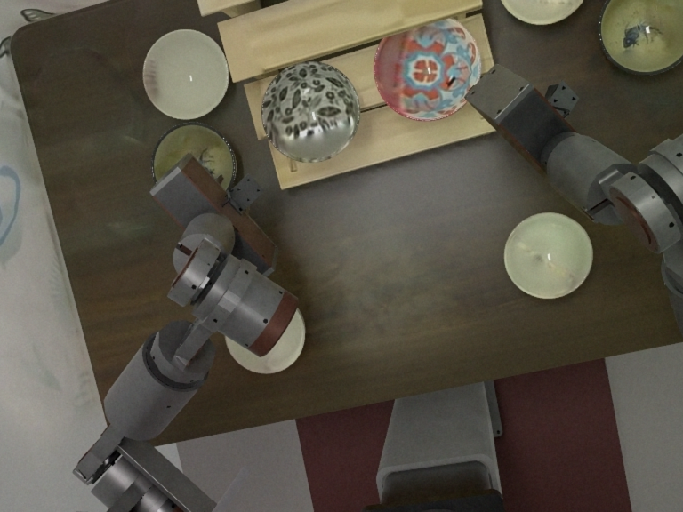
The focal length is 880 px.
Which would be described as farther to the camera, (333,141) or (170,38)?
(170,38)

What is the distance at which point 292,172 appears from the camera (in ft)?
3.693

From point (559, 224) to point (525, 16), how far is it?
26.3cm

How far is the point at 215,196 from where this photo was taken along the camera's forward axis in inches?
37.39

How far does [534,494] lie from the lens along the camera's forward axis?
1620 mm

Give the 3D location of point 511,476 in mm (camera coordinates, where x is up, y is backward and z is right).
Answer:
(-406, -1622, 313)

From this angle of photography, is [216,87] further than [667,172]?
Yes

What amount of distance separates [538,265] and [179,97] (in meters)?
0.523

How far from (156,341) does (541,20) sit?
612mm

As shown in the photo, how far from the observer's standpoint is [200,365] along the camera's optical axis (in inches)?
33.58

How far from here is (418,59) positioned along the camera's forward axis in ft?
3.354

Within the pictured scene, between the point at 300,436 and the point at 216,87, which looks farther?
the point at 300,436

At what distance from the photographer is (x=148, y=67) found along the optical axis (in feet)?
3.727

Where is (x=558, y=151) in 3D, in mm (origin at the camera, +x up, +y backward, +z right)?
(89, -751, 185)

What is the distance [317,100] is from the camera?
104.3 cm

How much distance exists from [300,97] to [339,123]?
0.056 metres

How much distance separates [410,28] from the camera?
0.971 meters
